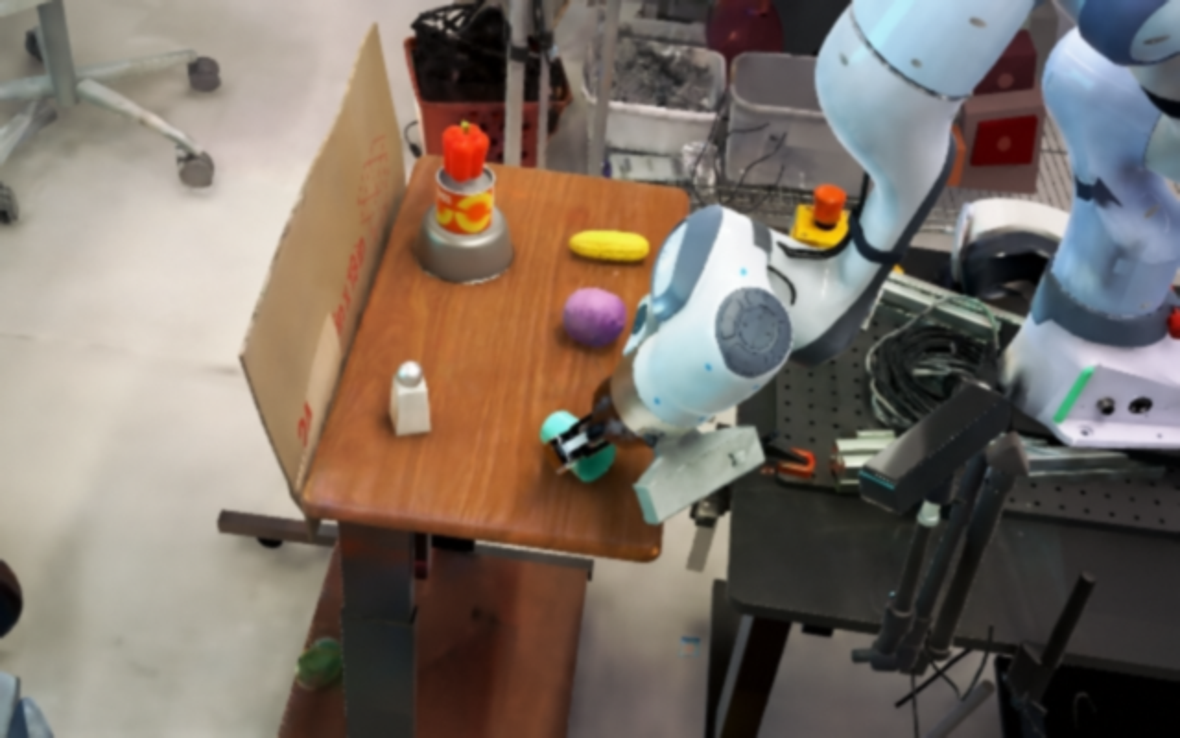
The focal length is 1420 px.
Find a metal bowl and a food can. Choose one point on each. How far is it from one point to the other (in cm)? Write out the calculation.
Metal bowl: pixel (454, 249), depth ≈ 159.3 cm
Food can: pixel (472, 211), depth ≈ 157.9 cm
Difference across the image ≈ 4.7 cm
Depth difference = 159.3 - 157.9 = 1.4 cm
Distance = sqrt(difference across the image^2 + depth difference^2) = sqrt(4.7^2 + 1.4^2) = 4.9 cm
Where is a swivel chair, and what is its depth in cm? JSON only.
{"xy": [58, 50], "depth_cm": 290.0}
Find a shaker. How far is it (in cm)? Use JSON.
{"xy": [415, 401], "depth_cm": 140.6}
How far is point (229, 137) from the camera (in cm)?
310.4
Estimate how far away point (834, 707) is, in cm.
215.0
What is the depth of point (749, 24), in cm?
302.5
